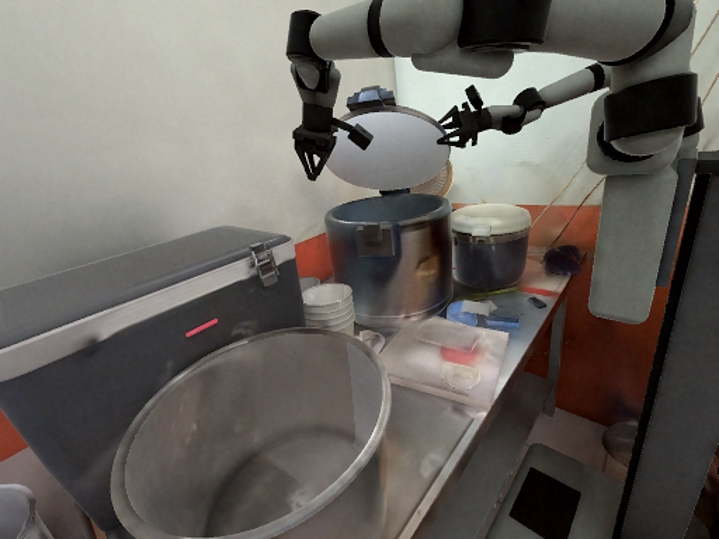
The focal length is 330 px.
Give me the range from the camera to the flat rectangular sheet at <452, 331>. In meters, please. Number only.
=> 0.850
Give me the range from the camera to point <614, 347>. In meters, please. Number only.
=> 1.319
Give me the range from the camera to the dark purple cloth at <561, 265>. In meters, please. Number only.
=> 1.113
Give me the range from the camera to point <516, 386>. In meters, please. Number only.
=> 1.464
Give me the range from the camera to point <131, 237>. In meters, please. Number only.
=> 0.841
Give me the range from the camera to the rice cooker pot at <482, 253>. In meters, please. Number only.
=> 1.035
